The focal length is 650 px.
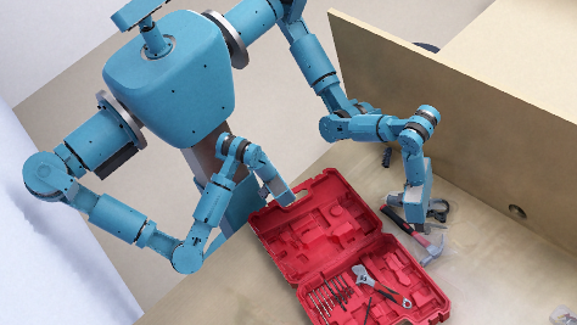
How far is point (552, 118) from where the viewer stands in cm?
135.2

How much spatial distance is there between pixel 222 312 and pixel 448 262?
2.009 ft

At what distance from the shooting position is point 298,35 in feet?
5.866

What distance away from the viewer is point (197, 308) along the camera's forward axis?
1.776 meters

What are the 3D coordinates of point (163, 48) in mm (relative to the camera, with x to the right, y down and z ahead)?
(-295, -271, 1539)

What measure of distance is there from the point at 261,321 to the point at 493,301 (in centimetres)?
58.6

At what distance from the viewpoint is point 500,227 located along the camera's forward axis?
1.721 meters

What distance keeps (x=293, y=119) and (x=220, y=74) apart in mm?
1621

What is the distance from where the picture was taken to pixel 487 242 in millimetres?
1700

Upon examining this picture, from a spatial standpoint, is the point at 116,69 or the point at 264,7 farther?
the point at 264,7

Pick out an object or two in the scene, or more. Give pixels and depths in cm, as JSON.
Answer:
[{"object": "red drill case", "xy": [300, 229], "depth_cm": 181.7}, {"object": "adjustable wrench", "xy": [382, 289], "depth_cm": 164.8}]

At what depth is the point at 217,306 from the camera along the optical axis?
1767 millimetres

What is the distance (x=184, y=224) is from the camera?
295.2cm

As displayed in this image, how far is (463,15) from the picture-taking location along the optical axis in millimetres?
3396

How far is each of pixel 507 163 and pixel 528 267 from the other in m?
0.272

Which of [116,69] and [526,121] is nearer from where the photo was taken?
[526,121]

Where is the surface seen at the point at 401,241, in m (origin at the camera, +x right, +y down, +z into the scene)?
(0.302, 0.213, 1.762)

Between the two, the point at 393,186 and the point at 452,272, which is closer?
the point at 452,272
